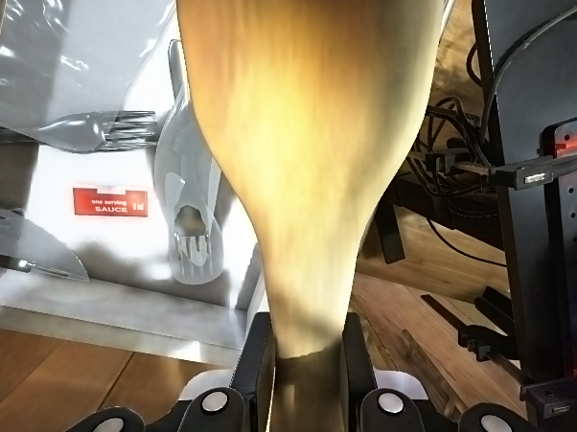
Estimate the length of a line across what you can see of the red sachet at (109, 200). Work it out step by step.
Real size ~ 2.4 cm
Edge pixels: (109, 216), (110, 185)
Apparent size = sqrt((110 - 109)**2 + (216 - 185)**2) = 31 px
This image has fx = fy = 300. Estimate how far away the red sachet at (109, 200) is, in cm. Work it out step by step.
Depth = focal length * real size / apparent size = 300 * 2.4 / 31 = 23.2 cm
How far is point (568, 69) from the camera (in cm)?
27.1
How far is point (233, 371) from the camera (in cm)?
7.8
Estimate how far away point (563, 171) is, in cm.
24.1
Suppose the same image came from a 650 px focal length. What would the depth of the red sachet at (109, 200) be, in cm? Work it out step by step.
Depth = focal length * real size / apparent size = 650 * 2.4 / 31 = 50.3 cm
